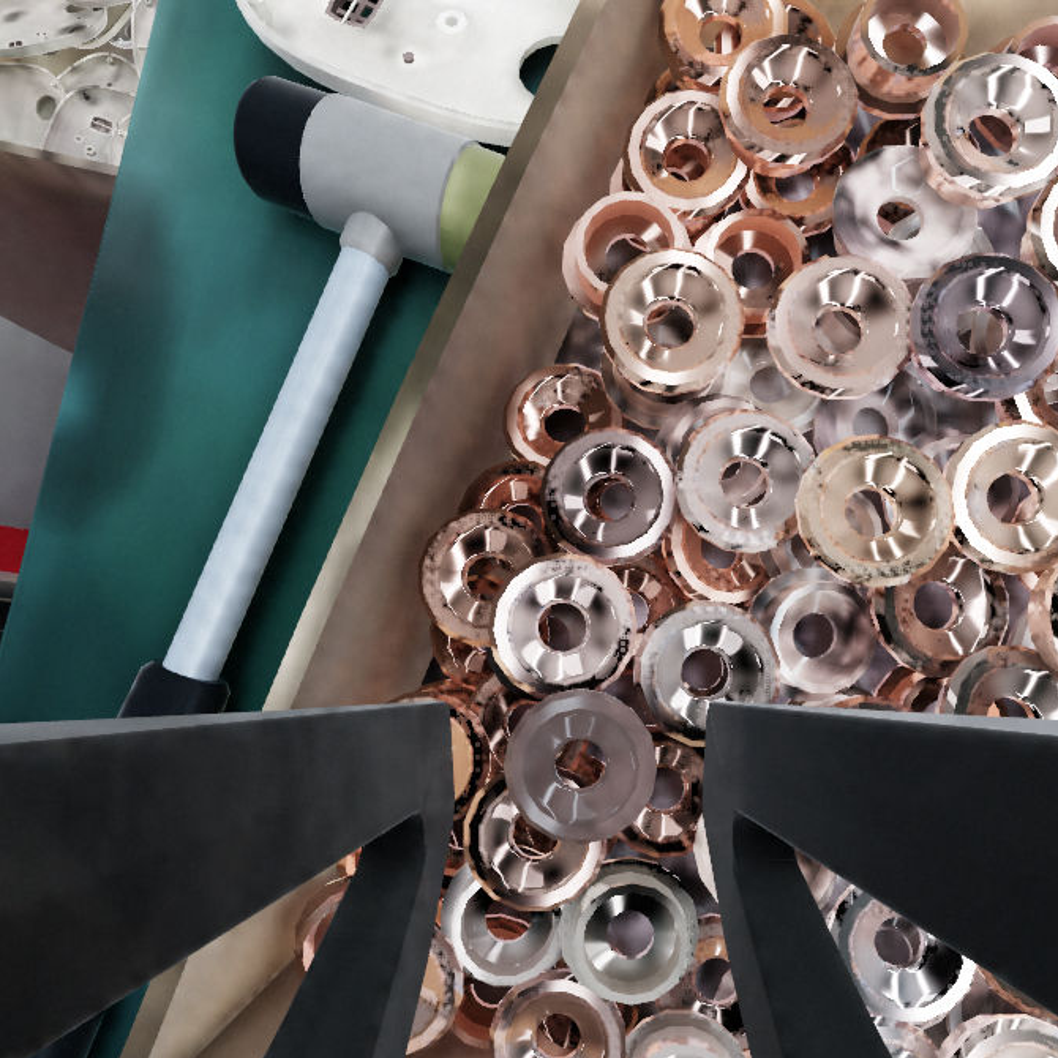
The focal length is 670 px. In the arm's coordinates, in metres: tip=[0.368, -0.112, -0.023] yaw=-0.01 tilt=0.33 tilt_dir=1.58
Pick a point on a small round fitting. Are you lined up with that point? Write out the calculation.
Small round fitting: at (613, 725)
Where the gripper would land: (580, 727)
Error right in the picture ≈ 0.005 m
Error up in the picture ≈ 0.001 m
Picture right, in the arm's axes = (cos(yaw), sin(yaw)) = (cos(-0.01), sin(-0.01)) = (1.000, -0.010)
Picture up, in the arm's axes = (-sin(yaw), cos(yaw)) = (0.010, 1.000)
Move = error right × picture right + error up × picture up = 0.005 × (1.000, -0.010) + 0.001 × (0.010, 1.000) = (0.005, 0.001) m
Goal = tip + move = (0.368, -0.112) + (0.005, 0.001) = (0.373, -0.111) m
Distance to move = √(0.005² + 0.001²) = 0.005 m
Lined up (within 0.02 m)? 0.005 < 0.02, so yes
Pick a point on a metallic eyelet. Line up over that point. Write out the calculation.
Metallic eyelet: at (874, 458)
Where the gripper would land: (580, 727)
Error right in the picture ≈ 0.041 m
Error up in the picture ≈ 0.038 m
Picture right, in the arm's axes = (cos(yaw), sin(yaw)) = (cos(-0.01), sin(-0.01)) = (1.000, -0.010)
Picture up, in the arm's axes = (-sin(yaw), cos(yaw)) = (0.010, 1.000)
Move = error right × picture right + error up × picture up = 0.041 × (1.000, -0.010) + 0.038 × (0.010, 1.000) = (0.041, 0.038) m
Goal = tip + move = (0.368, -0.112) + (0.041, 0.038) = (0.409, -0.074) m
Distance to move = √(0.041² + 0.038²) = 0.056 m
Lined up to begin with (within 0.02 m)? 0.056 ≥ 0.02, so no
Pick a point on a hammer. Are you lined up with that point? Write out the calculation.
Hammer: at (292, 161)
Where the gripper would land: (580, 727)
Error right in the picture ≈ -0.061 m
Error up in the picture ≈ 0.116 m
Picture right, in the arm's axes = (cos(yaw), sin(yaw)) = (cos(-0.01), sin(-0.01)) = (1.000, -0.010)
Picture up, in the arm's axes = (-sin(yaw), cos(yaw)) = (0.010, 1.000)
Move = error right × picture right + error up × picture up = -0.061 × (1.000, -0.010) + 0.116 × (0.010, 1.000) = (-0.060, 0.117) m
Goal = tip + move = (0.368, -0.112) + (-0.060, 0.117) = (0.308, 0.005) m
Distance to move = √((-0.060)² + 0.117²) = 0.131 m
Lined up (within 0.02 m)? 0.131 ≥ 0.02, so no
